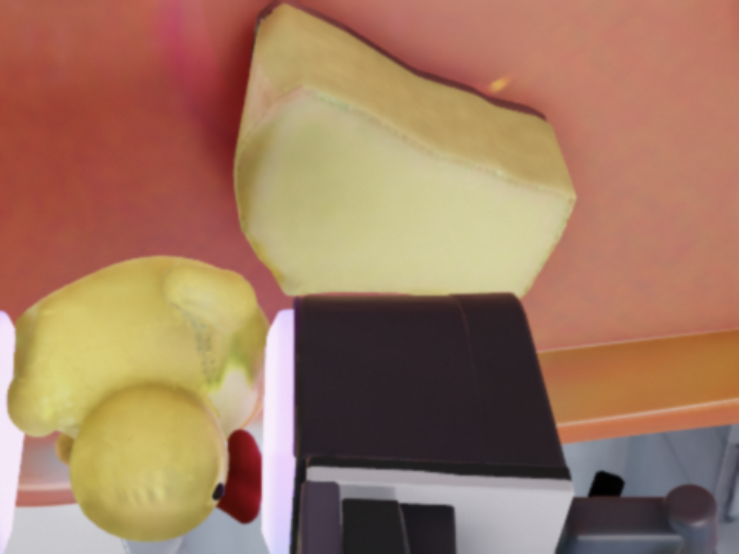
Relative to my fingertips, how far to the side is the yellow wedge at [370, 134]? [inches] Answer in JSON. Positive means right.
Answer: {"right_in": 1.3}
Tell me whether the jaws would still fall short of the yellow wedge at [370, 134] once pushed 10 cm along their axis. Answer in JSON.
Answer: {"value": false}
